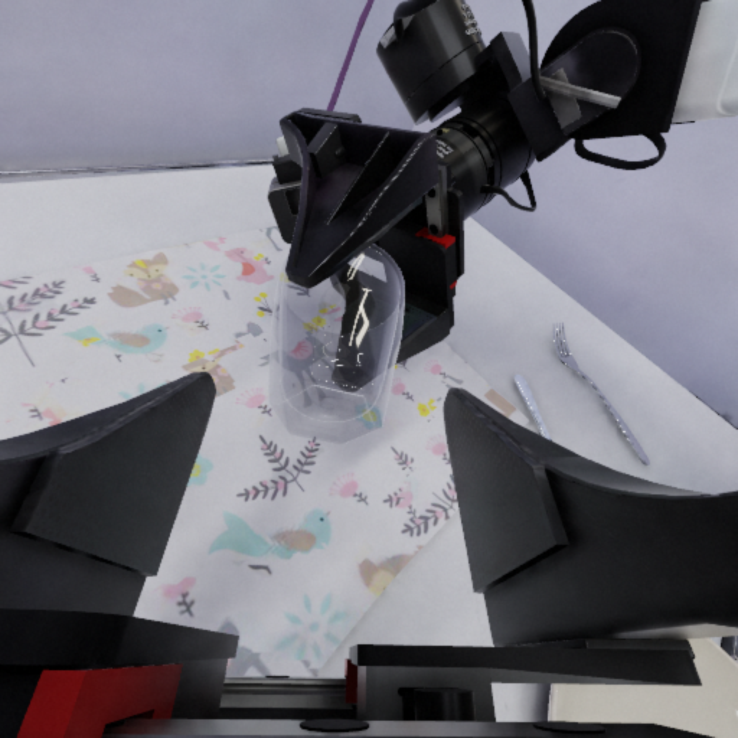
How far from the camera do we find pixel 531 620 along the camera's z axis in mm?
89

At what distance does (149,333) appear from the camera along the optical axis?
318mm

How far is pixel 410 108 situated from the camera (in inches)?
10.04

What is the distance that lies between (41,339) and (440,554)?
0.326m

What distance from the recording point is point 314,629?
232mm

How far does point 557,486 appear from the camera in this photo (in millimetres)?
79

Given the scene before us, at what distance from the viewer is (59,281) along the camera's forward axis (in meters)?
0.319

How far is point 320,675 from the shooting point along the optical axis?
221mm

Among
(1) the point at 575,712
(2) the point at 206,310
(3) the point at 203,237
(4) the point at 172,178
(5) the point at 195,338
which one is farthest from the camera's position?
(4) the point at 172,178

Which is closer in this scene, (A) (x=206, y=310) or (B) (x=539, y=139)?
(B) (x=539, y=139)

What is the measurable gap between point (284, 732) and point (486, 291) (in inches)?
21.82

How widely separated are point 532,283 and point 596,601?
60.2cm

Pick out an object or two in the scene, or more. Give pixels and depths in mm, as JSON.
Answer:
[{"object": "clear drinking glass", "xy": [346, 342], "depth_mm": 144}, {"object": "silver table knife", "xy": [525, 394], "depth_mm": 423}, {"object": "silver fork", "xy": [643, 457], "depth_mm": 430}]

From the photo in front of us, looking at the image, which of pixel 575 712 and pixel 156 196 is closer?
pixel 575 712

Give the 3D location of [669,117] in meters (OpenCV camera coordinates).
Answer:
(0.147, -0.123, 0.194)

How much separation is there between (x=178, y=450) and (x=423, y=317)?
146mm

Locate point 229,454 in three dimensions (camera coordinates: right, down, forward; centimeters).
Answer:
(-9.8, 6.0, 27.9)

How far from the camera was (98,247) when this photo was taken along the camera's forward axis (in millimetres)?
357
